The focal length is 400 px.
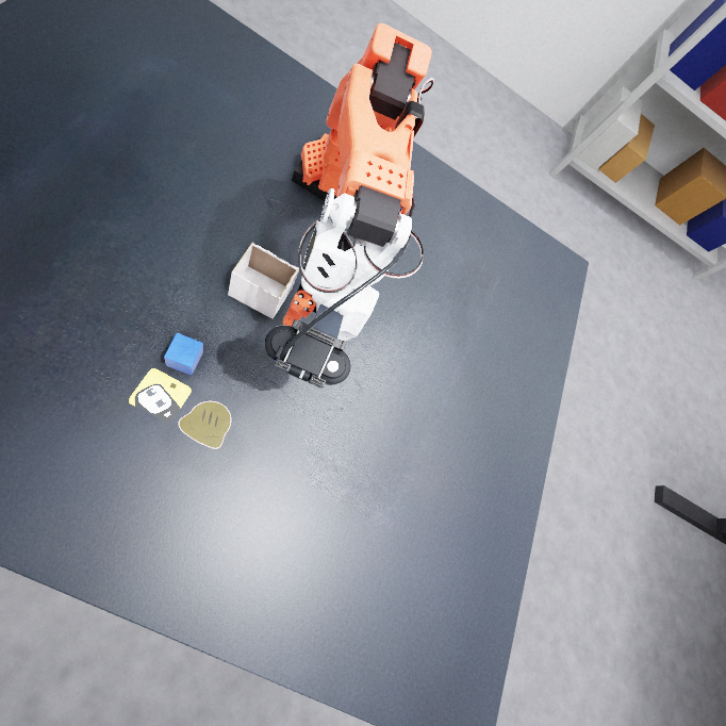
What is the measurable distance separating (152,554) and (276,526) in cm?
11.7

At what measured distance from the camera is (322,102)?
2.070 feet

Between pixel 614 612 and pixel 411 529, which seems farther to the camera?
pixel 614 612

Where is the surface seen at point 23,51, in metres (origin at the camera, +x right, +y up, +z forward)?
(-0.415, 0.380, 0.476)

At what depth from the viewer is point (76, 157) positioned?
0.457 metres

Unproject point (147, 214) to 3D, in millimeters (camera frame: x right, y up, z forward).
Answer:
(-258, 177, 466)

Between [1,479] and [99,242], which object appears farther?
[99,242]

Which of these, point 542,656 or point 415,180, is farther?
point 542,656

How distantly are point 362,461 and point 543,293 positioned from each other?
432 mm

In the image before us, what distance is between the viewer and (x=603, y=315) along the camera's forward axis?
6.172 feet

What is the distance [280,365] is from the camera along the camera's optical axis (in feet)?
0.943

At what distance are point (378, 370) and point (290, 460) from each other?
0.160 metres

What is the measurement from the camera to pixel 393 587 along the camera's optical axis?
0.432 m

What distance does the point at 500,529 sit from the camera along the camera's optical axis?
50.3cm

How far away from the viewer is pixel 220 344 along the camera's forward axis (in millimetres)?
448

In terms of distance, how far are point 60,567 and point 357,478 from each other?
0.290 meters

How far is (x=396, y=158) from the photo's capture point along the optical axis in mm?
311
